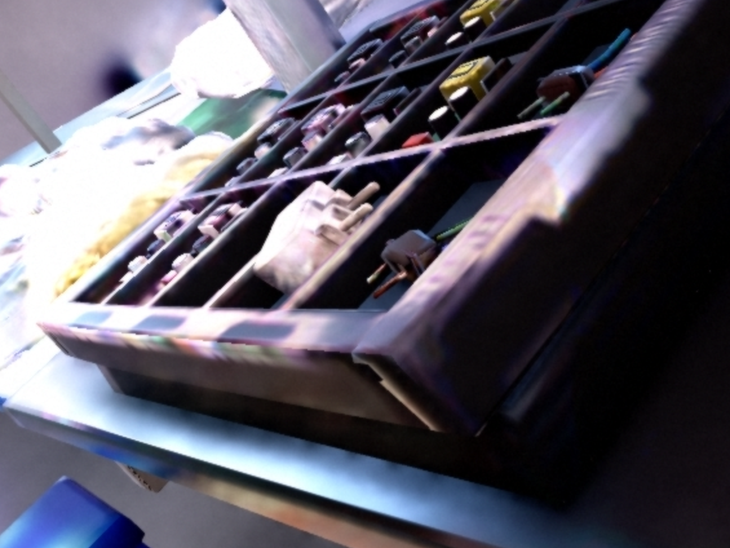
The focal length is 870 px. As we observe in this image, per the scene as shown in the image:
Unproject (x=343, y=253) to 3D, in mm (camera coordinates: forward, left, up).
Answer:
(342, 9, 8)

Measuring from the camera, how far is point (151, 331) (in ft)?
1.31

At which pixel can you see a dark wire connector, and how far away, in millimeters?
(548, 89), 371 millimeters

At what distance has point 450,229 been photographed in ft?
1.07

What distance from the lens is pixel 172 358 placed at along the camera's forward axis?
0.39 m

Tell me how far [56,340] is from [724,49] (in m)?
0.42

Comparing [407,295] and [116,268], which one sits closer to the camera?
[407,295]

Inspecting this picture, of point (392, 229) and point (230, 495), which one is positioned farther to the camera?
point (230, 495)

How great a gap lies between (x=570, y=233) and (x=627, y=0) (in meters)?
0.16

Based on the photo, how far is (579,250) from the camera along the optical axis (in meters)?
0.28

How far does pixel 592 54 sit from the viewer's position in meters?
0.41

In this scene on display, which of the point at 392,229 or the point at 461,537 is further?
the point at 392,229

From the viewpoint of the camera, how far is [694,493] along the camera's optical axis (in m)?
0.24

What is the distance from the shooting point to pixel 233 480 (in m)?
0.40

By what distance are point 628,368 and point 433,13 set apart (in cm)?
41.7

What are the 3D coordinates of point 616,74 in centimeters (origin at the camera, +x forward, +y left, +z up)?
(31.9, -9.2, 7.3)

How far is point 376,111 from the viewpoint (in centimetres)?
48.2

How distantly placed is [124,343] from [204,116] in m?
1.00
